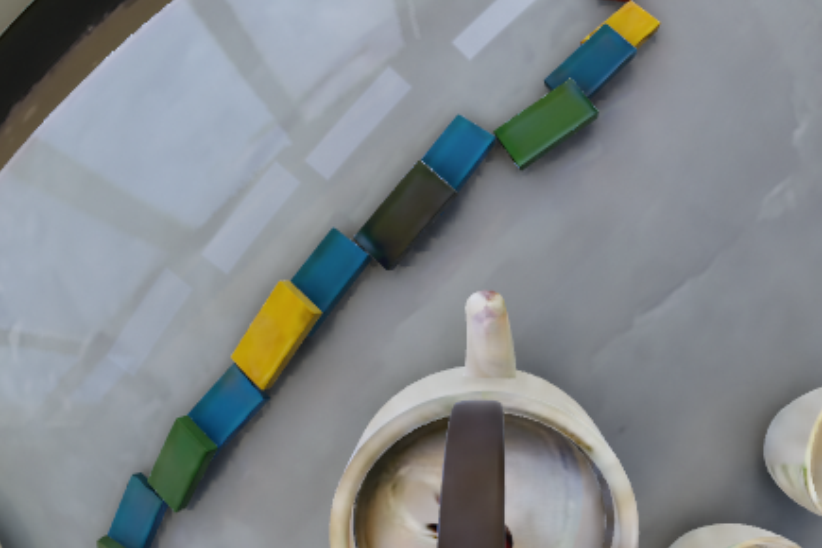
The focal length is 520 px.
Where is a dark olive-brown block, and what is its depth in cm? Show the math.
Location: (392, 216)
Endpoints: (371, 254), (439, 176)
Span in the image = √((439 - 371)² + (254 - 176)²) = 103 px
Real span ≈ 4.4 cm
Distance from the camera = focal length × real span / span in the image = 520 × 4.4 / 103 = 22.2 cm
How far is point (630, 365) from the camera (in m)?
0.21
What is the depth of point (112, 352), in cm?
20.9
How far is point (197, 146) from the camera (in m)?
0.24
